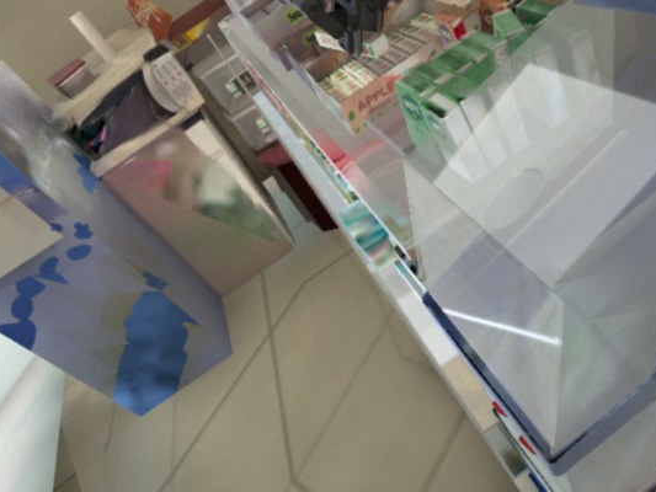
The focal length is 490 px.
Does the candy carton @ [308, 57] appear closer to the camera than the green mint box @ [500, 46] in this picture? No
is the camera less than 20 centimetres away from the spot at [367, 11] No
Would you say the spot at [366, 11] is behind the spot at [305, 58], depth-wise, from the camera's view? No
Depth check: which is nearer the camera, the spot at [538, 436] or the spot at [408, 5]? The spot at [538, 436]
